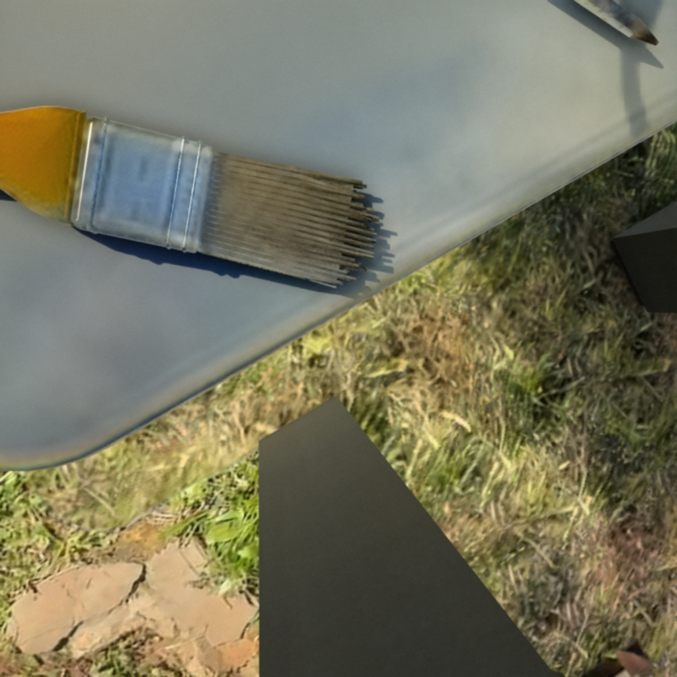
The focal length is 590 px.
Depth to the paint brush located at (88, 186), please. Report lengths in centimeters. about 13.5 centimetres
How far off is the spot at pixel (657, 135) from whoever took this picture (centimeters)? about 93.4 centimetres
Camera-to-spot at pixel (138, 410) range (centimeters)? about 15.5 centimetres
